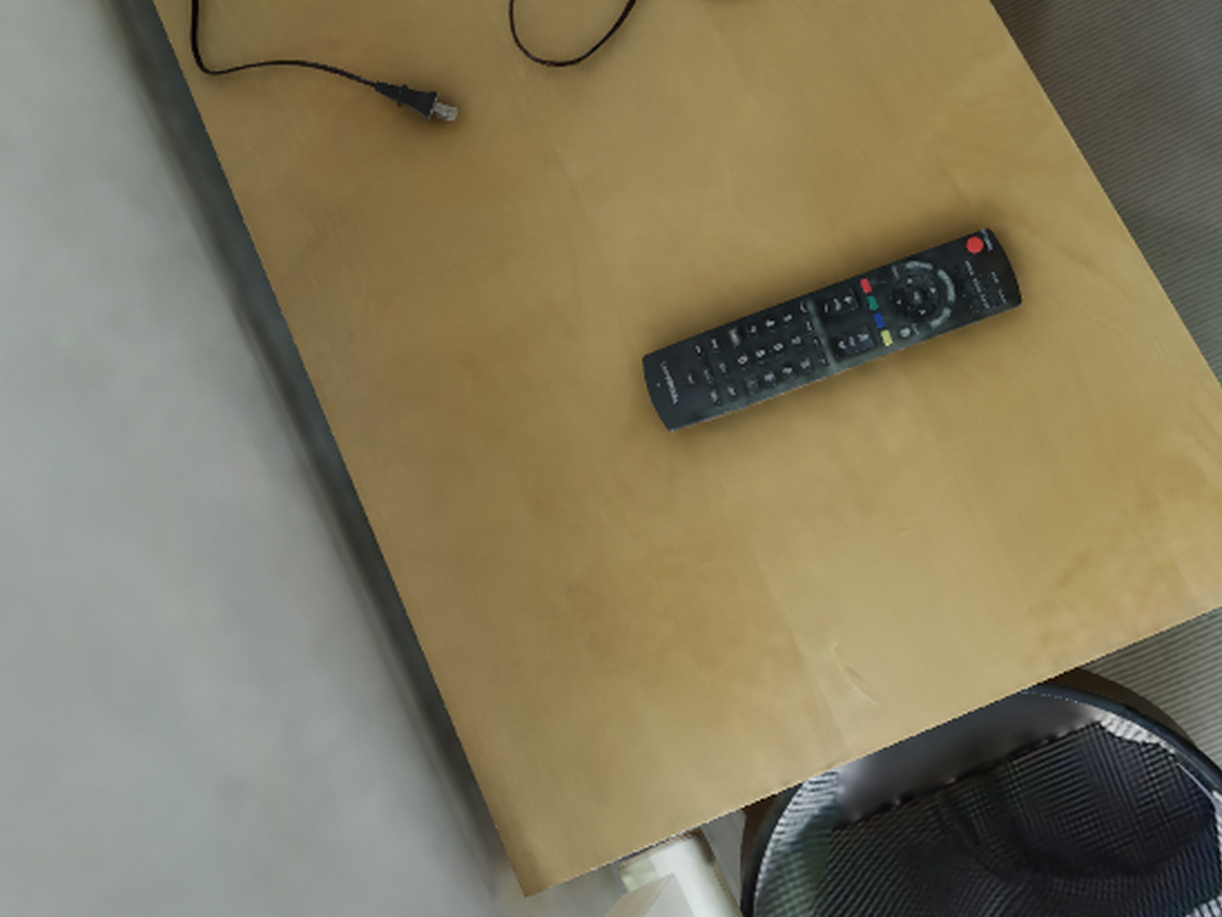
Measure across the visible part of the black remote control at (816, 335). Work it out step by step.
True size ≈ 21.2 cm
Edges: (650, 397), (1010, 264)
Apparent size = sqrt((1010 - 650)^2 + (397 - 264)^2) = 384 px
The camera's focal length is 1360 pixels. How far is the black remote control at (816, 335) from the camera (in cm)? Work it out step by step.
Distance = focal length * true size / apparent size = 1360 * 21.2 / 384 = 75.1 cm
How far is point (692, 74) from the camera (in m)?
0.847
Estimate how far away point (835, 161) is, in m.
0.813
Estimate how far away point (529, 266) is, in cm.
86.1
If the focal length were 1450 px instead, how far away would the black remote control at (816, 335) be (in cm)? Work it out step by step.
Distance = focal length * true size / apparent size = 1450 * 21.2 / 384 = 80.1 cm
